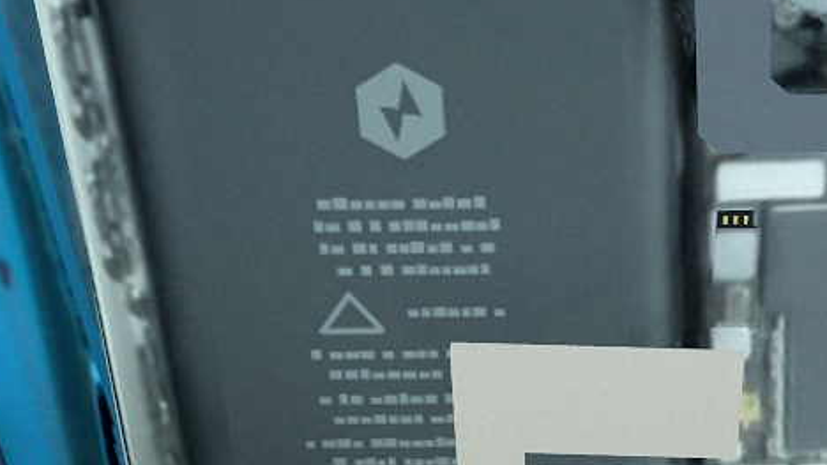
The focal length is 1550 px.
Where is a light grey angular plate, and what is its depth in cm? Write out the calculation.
Position in the image: (486, 396)
Opposite edges: (455, 454), (736, 454)
Span in pixels = 736 - 455 = 281 px
True span ≈ 1.9 cm
Depth = focal length · true span / span in pixels = 1550 · 1.9 / 281 = 10.5 cm
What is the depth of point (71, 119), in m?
0.118
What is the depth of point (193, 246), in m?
0.123
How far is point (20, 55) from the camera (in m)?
0.124
